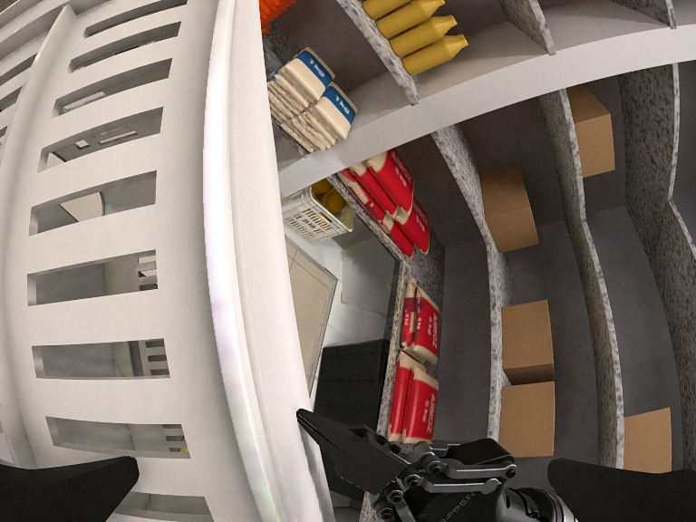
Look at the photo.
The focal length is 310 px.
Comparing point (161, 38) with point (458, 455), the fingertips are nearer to point (458, 455).
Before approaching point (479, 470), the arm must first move 0.069 metres to the right and 0.045 metres down.
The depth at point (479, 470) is 0.123 metres.
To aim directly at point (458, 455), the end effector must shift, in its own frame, down.
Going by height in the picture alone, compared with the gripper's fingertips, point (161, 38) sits higher.
